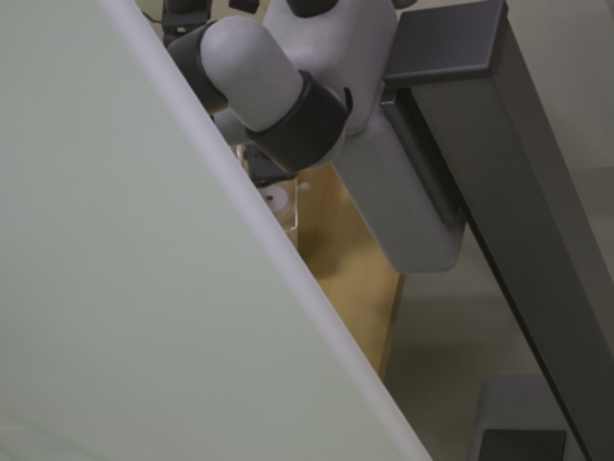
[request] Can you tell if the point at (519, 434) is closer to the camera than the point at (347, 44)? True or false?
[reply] false
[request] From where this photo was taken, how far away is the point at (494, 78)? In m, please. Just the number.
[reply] 1.48
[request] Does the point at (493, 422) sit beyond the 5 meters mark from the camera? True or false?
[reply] false
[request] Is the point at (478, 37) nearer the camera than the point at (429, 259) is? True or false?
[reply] true
